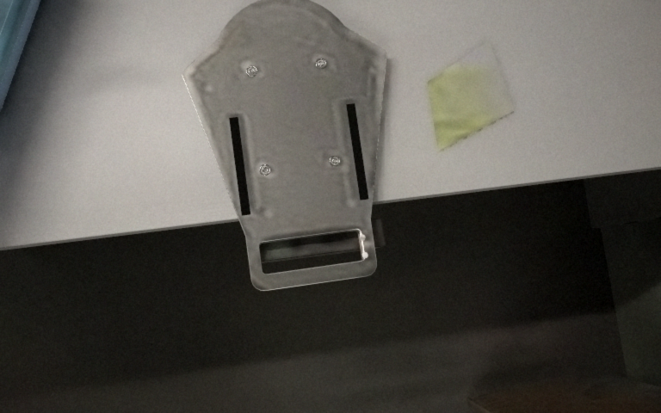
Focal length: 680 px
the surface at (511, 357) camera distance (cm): 133.1
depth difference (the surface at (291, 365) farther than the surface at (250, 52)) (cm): 63.4
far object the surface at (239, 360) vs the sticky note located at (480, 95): surface at (239, 360)
